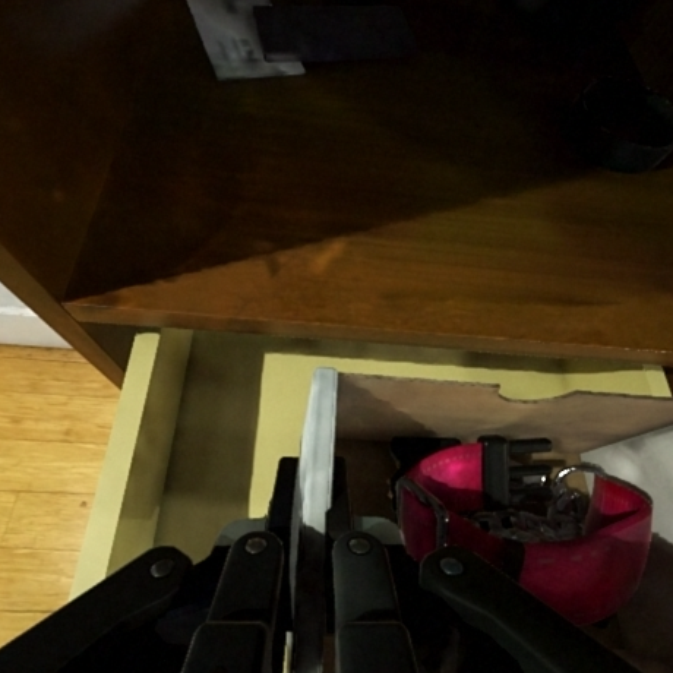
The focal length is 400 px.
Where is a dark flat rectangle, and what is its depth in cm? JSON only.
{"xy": [278, 35], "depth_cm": 24.7}
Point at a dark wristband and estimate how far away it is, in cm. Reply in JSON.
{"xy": [599, 144], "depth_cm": 23.3}
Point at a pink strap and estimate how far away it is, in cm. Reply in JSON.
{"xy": [599, 577], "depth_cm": 12.9}
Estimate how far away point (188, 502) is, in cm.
23.9
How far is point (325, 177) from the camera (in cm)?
21.4
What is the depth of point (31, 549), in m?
1.049
